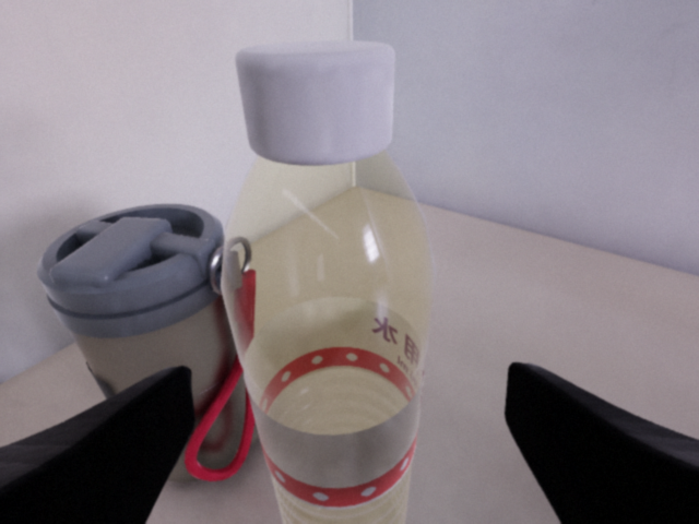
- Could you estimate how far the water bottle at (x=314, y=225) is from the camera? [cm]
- 7.5 centimetres.
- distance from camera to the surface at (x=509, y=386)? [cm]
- 12.0 centimetres.
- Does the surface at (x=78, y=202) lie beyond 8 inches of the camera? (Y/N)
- Y.
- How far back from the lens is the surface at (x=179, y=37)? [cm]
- 31.8 centimetres.
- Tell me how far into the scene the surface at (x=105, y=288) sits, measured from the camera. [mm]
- 147 millimetres.
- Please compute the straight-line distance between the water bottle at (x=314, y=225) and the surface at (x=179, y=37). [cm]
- 32.9 centimetres.
